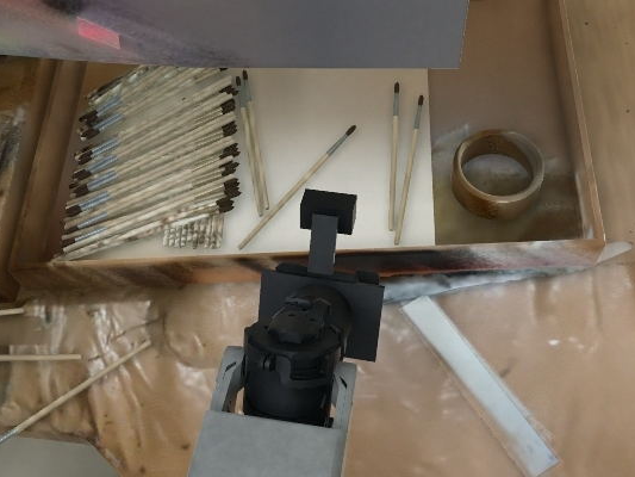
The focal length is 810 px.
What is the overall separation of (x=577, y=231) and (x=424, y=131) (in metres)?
0.203

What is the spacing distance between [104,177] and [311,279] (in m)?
0.356

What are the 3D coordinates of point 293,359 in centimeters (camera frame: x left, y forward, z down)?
(1.5, 52.7, 7.8)

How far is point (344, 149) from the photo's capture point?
3.048ft

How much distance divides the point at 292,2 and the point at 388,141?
0.448 m

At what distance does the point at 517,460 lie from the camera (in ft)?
2.452

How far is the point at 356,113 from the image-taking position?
954 millimetres

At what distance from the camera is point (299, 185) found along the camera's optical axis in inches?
35.48

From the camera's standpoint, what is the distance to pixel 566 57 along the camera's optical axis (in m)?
0.923

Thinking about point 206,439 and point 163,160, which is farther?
point 163,160

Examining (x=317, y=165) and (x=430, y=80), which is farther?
(x=430, y=80)

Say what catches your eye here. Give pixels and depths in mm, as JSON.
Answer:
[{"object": "ruler", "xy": [442, 345], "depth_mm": 807}, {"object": "brown tape roll", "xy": [468, 200], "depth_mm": 865}, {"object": "small paintbrush", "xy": [157, 174], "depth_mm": 907}]

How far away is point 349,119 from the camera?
3.117 feet

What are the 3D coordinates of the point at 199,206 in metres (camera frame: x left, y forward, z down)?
(0.128, 0.879, -0.034)

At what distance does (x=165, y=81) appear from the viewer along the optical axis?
99.6 centimetres

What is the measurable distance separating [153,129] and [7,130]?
0.530 feet

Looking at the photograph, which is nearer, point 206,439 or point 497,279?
point 206,439

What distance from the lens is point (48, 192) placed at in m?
0.910
